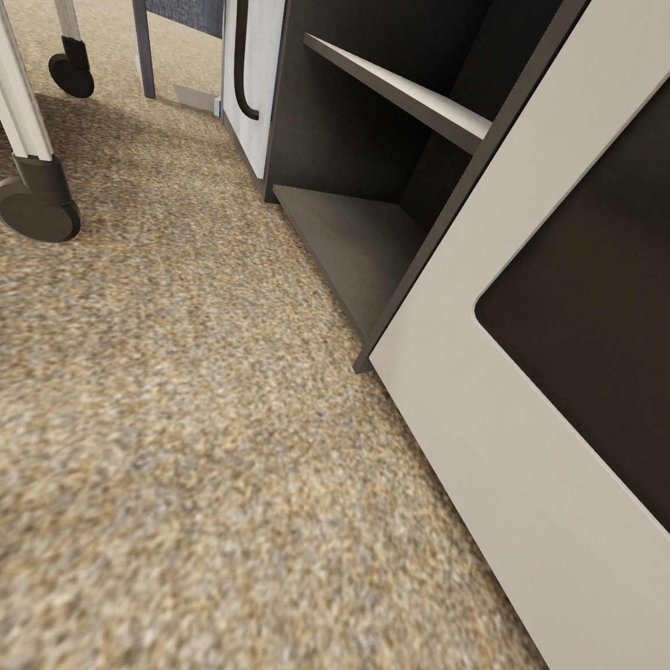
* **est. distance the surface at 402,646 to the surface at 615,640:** 4.0 inches
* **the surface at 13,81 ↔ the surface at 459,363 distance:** 13.4 inches
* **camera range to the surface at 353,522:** 7.6 inches
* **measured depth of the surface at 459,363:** 7.0 inches
